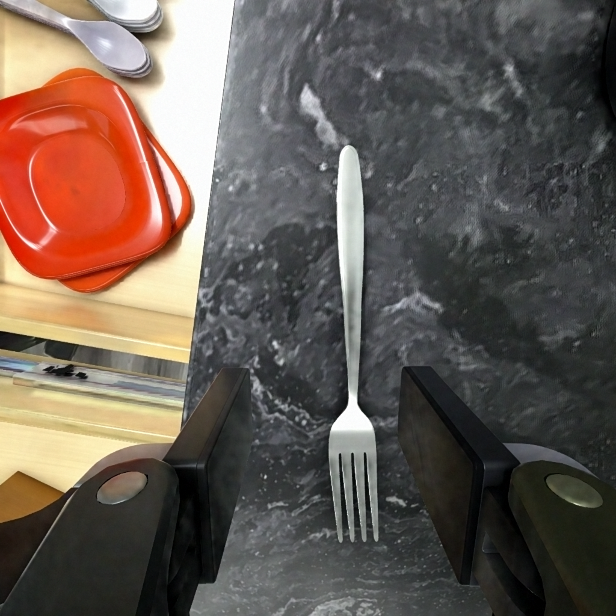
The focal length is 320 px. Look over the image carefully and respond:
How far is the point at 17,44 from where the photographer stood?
27.0 centimetres

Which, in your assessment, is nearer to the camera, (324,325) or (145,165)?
(324,325)

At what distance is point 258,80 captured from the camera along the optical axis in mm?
143

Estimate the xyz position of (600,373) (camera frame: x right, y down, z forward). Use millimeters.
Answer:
(158, 35, 174)

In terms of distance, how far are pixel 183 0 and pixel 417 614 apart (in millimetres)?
486

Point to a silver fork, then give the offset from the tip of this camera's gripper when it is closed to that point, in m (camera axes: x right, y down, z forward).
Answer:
(344, 434), offset (0.016, 0.045, 0.093)

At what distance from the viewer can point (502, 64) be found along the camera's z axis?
143mm

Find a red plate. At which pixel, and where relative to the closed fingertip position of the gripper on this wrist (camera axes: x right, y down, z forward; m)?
(73, 148), offset (-0.211, -0.165, 0.198)

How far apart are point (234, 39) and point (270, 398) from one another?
169mm

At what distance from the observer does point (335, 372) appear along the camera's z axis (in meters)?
0.17

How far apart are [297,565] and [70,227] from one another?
0.33 metres

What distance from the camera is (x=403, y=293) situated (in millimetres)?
164

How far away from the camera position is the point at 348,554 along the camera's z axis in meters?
0.20

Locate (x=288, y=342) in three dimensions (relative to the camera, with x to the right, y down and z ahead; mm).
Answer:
(-10, 18, 168)

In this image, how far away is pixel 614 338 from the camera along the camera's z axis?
0.559 feet

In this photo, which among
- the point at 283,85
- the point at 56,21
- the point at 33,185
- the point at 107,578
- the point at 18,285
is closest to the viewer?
the point at 107,578

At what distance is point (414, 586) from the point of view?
0.20m

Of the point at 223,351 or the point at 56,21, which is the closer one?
the point at 223,351

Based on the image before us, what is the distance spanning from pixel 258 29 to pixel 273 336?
0.14 m
